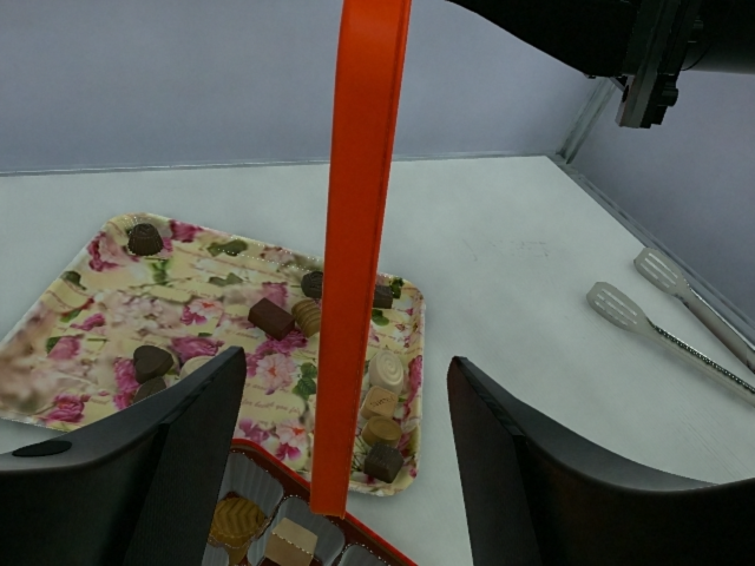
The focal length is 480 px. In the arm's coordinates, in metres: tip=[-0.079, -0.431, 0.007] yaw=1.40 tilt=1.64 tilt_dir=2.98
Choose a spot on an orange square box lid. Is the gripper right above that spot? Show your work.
Orange square box lid: at (385, 31)
Going straight down, the gripper lands at: (320, 435)
Error right in the image ~ -0.012 m (as if seen from straight overhead; perspective puts the point's pixel right of the landing spot)
Error up in the image ~ 0.010 m
Image right, in the arm's axes = (cos(yaw), sin(yaw)) = (cos(1.40), sin(1.40)) = (0.170, 0.985)
Image up, in the arm's axes = (-sin(yaw), cos(yaw)) = (-0.985, 0.170)
Move = error right * image right + error up * image up = -0.012 * (0.170, 0.985) + 0.010 * (-0.985, 0.170) = (-0.012, -0.010) m
Goal = tip + move = (-0.079, -0.431) + (-0.012, -0.010) = (-0.091, -0.441) m
Length of the move = sqrt((-0.012)**2 + (-0.010)**2) = 0.016 m
Lined up (within 0.02 m)? 0.016 < 0.02, so yes
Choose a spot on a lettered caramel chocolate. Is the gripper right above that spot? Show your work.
Lettered caramel chocolate: at (385, 406)
Going straight down, the gripper lands at: (320, 435)
Error right in the image ~ 0.064 m
Error up in the image ~ 0.106 m
Image right, in the arm's axes = (cos(yaw), sin(yaw)) = (cos(1.40), sin(1.40)) = (0.170, 0.985)
Image up, in the arm's axes = (-sin(yaw), cos(yaw)) = (-0.985, 0.170)
Move = error right * image right + error up * image up = 0.064 * (0.170, 0.985) + 0.106 * (-0.985, 0.170) = (-0.094, 0.081) m
Goal = tip + move = (-0.079, -0.431) + (-0.094, 0.081) = (-0.173, -0.350) m
Length of the move = sqrt((-0.094)**2 + 0.081**2) = 0.124 m
Lined up (within 0.02 m)? 0.124 >= 0.02, so no
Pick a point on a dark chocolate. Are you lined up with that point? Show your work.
Dark chocolate: at (142, 238)
Going straight down, the gripper lands at: (320, 435)
Error right in the image ~ -0.156 m
Error up in the image ~ 0.237 m
Image right, in the arm's axes = (cos(yaw), sin(yaw)) = (cos(1.40), sin(1.40)) = (0.170, 0.985)
Image up, in the arm's axes = (-sin(yaw), cos(yaw)) = (-0.985, 0.170)
Move = error right * image right + error up * image up = -0.156 * (0.170, 0.985) + 0.237 * (-0.985, 0.170) = (-0.260, -0.113) m
Goal = tip + move = (-0.079, -0.431) + (-0.260, -0.113) = (-0.339, -0.544) m
Length of the move = sqrt((-0.260)**2 + (-0.113)**2) = 0.283 m
Lined up (within 0.02 m)? 0.283 >= 0.02, so no
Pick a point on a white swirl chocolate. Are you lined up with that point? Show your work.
White swirl chocolate: at (389, 379)
Going straight down, the gripper lands at: (320, 435)
Error right in the image ~ 0.068 m
Error up in the image ~ 0.130 m
Image right, in the arm's axes = (cos(yaw), sin(yaw)) = (cos(1.40), sin(1.40)) = (0.170, 0.985)
Image up, in the arm's axes = (-sin(yaw), cos(yaw)) = (-0.985, 0.170)
Move = error right * image right + error up * image up = 0.068 * (0.170, 0.985) + 0.130 * (-0.985, 0.170) = (-0.116, 0.089) m
Goal = tip + move = (-0.079, -0.431) + (-0.116, 0.089) = (-0.195, -0.342) m
Length of the move = sqrt((-0.116)**2 + 0.089**2) = 0.146 m
Lined up (within 0.02 m)? 0.146 >= 0.02, so no
